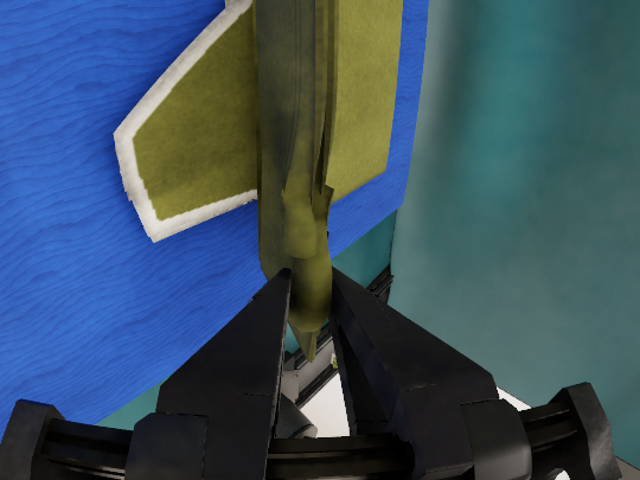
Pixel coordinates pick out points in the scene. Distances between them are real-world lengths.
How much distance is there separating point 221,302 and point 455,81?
1.458 feet

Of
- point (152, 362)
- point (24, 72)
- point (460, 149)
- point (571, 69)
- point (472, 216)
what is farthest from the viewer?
point (472, 216)

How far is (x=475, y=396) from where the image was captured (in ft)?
0.245

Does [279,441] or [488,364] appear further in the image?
[488,364]

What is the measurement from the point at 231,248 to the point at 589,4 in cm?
49.5

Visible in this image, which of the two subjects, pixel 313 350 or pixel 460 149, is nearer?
pixel 313 350

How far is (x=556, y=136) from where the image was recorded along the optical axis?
0.446m

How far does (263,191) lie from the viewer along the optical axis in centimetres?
20.2

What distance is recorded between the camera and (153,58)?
152 millimetres

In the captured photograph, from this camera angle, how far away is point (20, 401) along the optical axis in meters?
0.066

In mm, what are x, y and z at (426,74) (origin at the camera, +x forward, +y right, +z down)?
(504, 157, -234)

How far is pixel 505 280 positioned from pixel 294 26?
0.599 meters

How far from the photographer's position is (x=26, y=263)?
0.459 feet

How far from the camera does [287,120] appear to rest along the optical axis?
5.51 inches

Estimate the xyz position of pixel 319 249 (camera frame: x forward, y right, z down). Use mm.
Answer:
(129, 0, 3)

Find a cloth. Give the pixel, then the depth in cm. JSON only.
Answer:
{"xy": [312, 113], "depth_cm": 12.0}

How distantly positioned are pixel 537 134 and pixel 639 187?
0.164m

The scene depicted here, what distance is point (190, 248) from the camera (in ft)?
0.731
